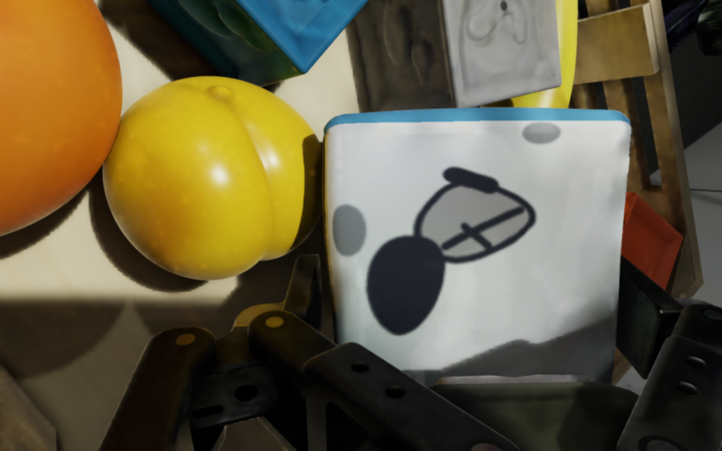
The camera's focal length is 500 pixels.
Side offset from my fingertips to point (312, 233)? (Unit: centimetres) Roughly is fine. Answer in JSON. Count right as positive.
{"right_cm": -5}
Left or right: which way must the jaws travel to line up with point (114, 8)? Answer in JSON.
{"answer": "left"}
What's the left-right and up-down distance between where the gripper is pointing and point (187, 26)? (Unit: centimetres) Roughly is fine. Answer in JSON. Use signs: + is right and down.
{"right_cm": -8, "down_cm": -8}
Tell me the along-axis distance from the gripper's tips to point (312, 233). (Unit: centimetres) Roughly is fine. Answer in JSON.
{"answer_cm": 3}
